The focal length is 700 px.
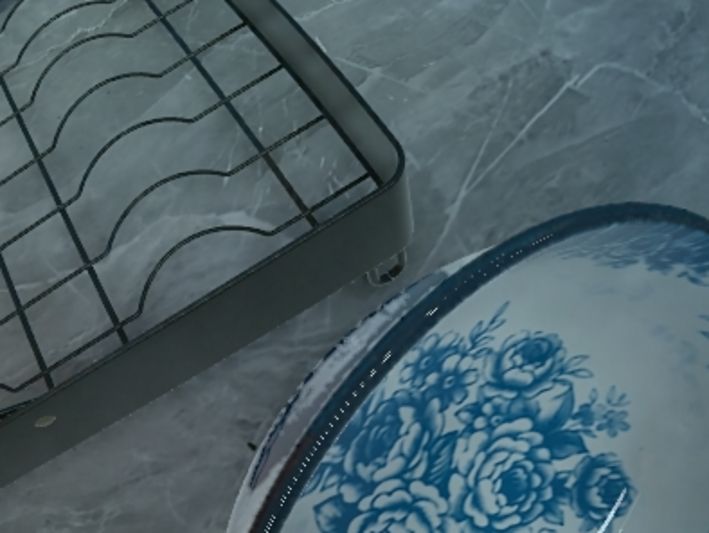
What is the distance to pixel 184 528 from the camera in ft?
0.86

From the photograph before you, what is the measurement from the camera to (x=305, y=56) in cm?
27.0

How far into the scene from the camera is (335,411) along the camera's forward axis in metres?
0.07

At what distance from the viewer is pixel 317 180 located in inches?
12.42

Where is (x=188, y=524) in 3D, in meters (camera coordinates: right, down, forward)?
(-0.065, 0.104, 0.262)

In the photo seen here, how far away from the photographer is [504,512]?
14.0 cm

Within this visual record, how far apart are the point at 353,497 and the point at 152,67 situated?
295 mm

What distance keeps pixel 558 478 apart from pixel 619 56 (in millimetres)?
251

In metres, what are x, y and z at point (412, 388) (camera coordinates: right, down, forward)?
(0.011, 0.021, 0.124)

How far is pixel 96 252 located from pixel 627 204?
278mm

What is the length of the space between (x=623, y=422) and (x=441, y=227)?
6.68 inches

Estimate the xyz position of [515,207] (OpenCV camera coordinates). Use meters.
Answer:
(0.070, -0.025, 0.300)

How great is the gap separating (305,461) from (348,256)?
7.07 inches

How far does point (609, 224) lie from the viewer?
8.3 cm

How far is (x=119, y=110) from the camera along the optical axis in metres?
0.35

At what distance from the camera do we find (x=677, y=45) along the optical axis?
1.063ft

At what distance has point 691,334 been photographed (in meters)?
0.12
